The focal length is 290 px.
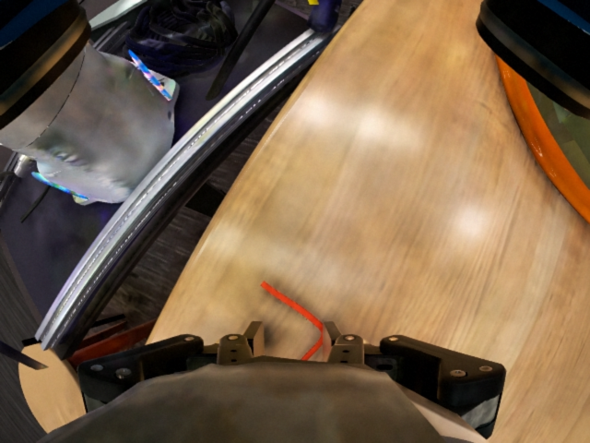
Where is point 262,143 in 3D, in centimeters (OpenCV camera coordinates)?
(-2.1, -5.0, 18.1)

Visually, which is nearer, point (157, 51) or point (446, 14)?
point (446, 14)

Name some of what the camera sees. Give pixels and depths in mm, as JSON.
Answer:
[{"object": "small red string", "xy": [266, 285], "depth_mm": 161}]

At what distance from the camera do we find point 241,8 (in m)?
0.321

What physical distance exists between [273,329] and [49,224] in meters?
0.357

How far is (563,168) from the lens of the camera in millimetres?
144

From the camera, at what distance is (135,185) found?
0.271 metres

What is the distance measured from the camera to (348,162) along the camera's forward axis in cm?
17.5

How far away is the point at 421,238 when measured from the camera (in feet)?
0.543

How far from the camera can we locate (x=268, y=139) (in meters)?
0.181

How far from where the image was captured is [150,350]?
0.092 m

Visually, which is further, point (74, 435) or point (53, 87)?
point (53, 87)

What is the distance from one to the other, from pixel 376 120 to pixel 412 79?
0.155 ft

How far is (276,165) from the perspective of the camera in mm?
178

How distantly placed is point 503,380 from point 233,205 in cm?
16.2

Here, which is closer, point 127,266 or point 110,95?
point 110,95

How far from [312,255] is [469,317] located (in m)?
0.111

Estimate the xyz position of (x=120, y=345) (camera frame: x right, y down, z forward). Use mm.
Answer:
(-557, 395, 754)
